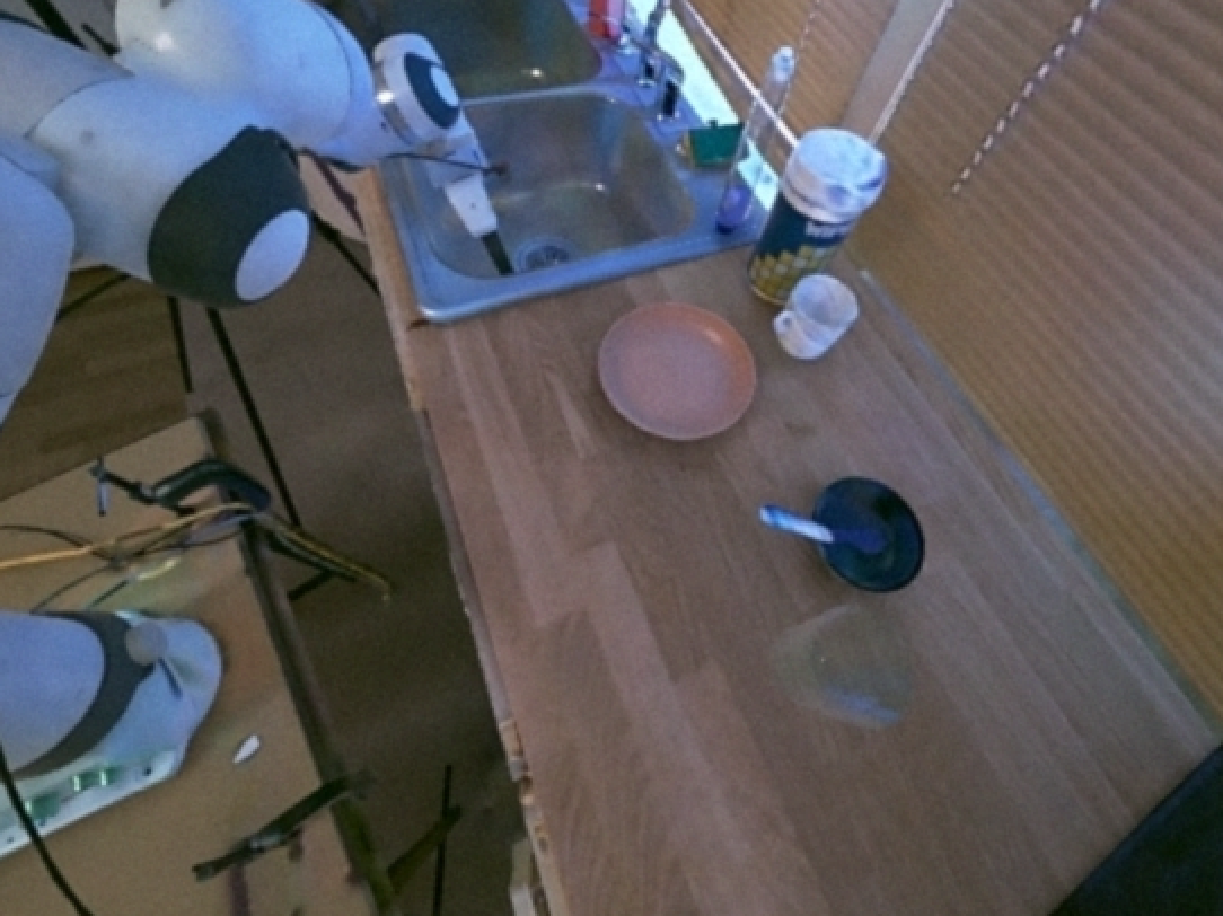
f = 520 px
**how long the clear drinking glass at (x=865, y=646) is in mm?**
130

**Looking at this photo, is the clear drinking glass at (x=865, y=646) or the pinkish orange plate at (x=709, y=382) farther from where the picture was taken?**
pinkish orange plate

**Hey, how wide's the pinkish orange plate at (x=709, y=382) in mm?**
195

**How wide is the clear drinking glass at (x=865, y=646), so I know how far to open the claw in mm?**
86

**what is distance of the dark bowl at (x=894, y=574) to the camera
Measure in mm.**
549

